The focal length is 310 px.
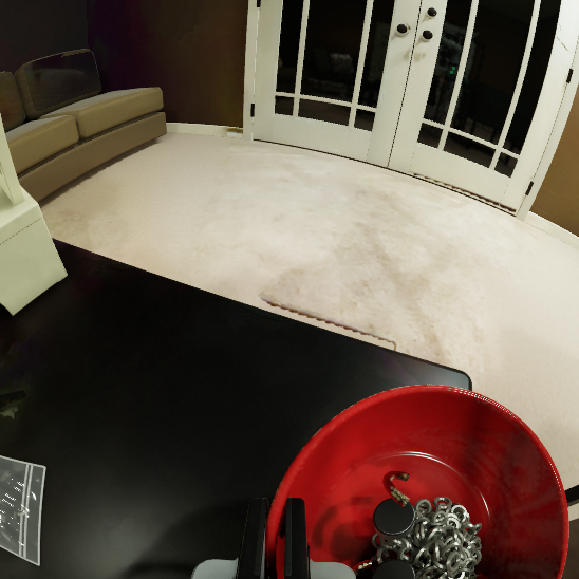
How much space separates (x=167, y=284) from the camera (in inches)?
10.83

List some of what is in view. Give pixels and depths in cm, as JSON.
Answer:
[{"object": "small clear bag", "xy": [11, 496], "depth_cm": 10.8}]

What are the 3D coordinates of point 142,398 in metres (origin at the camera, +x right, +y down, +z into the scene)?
(-0.105, 0.077, 0.191)

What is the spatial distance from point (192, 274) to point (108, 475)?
33.26 inches

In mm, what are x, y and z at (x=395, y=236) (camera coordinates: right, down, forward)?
(443, -225, 1215)

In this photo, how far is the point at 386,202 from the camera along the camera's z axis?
1442mm

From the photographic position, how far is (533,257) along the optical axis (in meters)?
1.264

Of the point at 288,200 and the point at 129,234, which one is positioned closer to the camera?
the point at 129,234

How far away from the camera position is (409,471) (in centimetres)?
12.1

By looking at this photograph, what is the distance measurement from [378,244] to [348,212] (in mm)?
247

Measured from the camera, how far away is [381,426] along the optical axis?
0.407 feet

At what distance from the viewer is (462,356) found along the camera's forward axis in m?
0.785

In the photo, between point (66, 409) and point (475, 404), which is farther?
point (66, 409)

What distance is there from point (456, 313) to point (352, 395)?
2.863ft

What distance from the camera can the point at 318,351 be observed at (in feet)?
0.770

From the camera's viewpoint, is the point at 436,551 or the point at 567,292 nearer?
the point at 436,551

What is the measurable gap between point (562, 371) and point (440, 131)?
1.452 meters

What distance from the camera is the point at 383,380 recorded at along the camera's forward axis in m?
0.218
